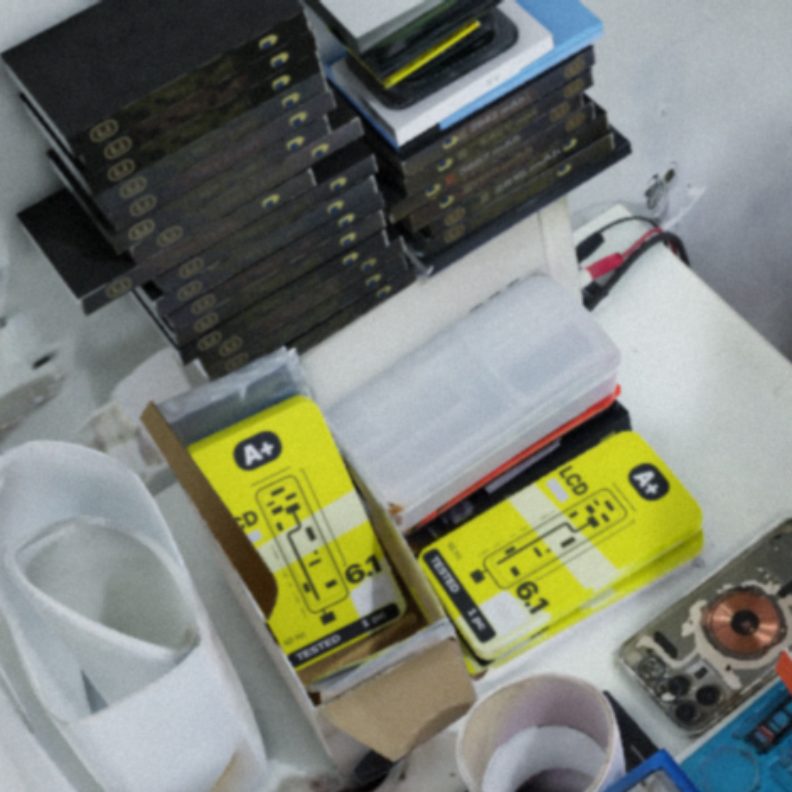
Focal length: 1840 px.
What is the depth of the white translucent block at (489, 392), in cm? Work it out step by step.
Actual size ~ 19.1 cm
Opposite edges: (359, 478), (597, 321)
Size in the image = sqrt((597 - 359)**2 + (478 - 321)**2) = 285 px
Depth = focal length * actual size / size in the image = 1840 * 19.1 / 285 = 123.3 cm
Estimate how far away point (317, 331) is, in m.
1.140
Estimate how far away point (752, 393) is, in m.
1.290
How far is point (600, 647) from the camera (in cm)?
118.5
